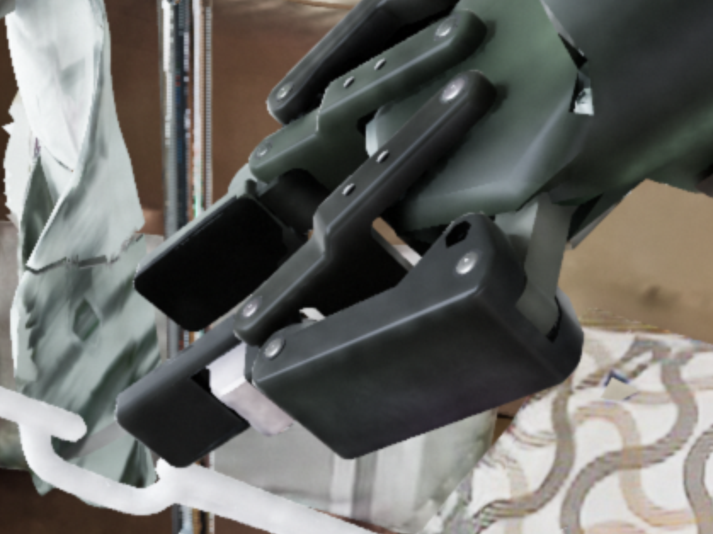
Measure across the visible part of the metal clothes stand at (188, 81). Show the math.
True span: about 2.5 cm
Endpoints: (160, 81), (212, 81)
Apparent span = 212 - 160 = 52 px
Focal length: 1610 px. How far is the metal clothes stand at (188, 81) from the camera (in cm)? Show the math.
Distance = focal length * true span / apparent span = 1610 * 2.5 / 52 = 77.4 cm
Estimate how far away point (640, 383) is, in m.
1.670
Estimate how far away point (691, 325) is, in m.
1.826
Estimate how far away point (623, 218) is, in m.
1.819
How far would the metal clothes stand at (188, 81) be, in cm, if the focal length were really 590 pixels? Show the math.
Distance = focal length * true span / apparent span = 590 * 2.5 / 52 = 28.4 cm
